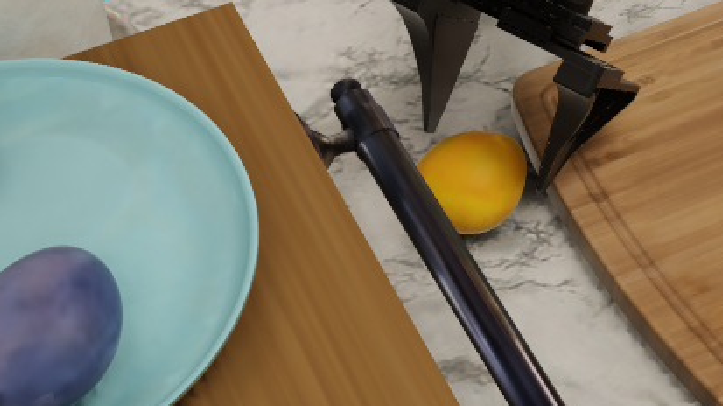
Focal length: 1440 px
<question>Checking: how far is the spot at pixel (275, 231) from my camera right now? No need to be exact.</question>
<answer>About 69 centimeters.</answer>
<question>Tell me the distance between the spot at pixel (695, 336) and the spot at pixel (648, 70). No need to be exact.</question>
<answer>Approximately 20 centimeters.</answer>
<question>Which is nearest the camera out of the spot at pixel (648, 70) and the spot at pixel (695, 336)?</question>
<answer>The spot at pixel (695, 336).</answer>
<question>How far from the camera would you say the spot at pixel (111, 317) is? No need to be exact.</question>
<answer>61 centimeters, roughly.</answer>
